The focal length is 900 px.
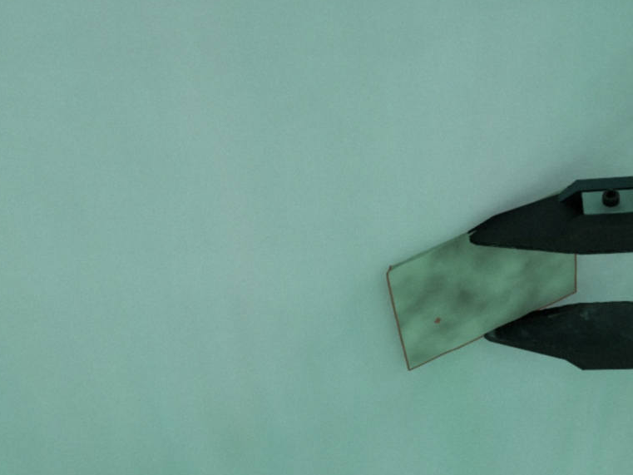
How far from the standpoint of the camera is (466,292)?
301mm

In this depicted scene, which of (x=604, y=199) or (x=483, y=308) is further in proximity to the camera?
(x=483, y=308)

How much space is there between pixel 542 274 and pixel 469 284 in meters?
0.030

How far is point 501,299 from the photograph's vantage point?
310 mm

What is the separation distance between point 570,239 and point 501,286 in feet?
0.136

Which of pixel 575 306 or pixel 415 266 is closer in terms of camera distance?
pixel 415 266

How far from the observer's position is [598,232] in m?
0.264

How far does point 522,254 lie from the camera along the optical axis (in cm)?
29.9

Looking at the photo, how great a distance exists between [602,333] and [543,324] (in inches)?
0.80

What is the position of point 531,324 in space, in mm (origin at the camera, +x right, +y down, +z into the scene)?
(76, 31, 317)

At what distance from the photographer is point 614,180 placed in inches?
10.77

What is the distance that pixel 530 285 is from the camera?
12.29 inches

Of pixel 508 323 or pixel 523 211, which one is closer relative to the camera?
pixel 523 211

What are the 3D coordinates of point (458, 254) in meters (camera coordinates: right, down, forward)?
(0.046, 0.006, 0.288)

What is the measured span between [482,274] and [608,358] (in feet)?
0.178

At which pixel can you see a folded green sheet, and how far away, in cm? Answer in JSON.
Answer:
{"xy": [492, 289], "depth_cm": 30.5}

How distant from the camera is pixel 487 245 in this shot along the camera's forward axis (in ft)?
0.928

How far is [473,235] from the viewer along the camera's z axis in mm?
284
